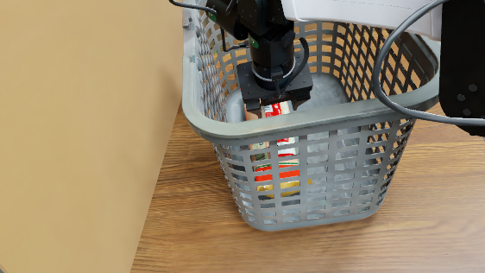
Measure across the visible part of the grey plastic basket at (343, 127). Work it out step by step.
Real size ~ 26.9 cm
Edge pixels: (183, 115), (409, 136)
Apparent size = sqrt((409 - 183)**2 + (136 - 115)**2) = 227 px
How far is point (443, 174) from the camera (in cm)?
69.7
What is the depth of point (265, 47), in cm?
53.3
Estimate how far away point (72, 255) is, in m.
0.54
